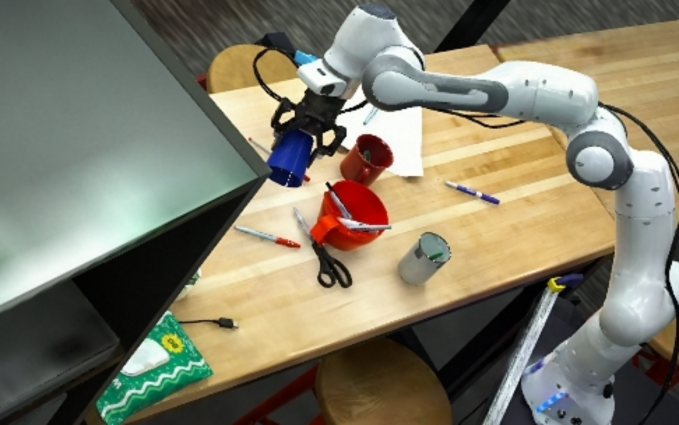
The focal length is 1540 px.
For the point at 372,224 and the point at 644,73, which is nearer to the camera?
the point at 372,224

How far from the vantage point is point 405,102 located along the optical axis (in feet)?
9.057

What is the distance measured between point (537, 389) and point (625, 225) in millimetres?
431

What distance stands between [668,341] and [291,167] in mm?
1424

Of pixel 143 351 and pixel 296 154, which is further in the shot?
pixel 296 154

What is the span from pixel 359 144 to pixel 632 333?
70.7 cm

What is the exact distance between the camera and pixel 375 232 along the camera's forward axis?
3.029m

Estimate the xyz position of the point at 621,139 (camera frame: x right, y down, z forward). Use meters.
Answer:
(0.507, -0.132, 2.789)

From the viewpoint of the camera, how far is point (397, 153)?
10.866 ft

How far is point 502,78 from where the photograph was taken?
2766 millimetres

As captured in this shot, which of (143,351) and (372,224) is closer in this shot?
(143,351)

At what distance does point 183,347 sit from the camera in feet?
8.769

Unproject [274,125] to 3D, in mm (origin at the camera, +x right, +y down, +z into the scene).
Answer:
(-124, -166, 2929)

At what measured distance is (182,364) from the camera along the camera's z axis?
2.635 metres

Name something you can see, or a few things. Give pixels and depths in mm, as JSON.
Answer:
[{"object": "dark red mug", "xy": [370, 169], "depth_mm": 3134}, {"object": "stool", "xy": [405, 421], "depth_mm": 3304}, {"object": "black scissors", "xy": [326, 266], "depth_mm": 2984}]

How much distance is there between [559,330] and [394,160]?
0.508 meters

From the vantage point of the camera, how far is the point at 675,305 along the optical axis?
9.485ft

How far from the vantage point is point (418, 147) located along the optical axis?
3353 mm
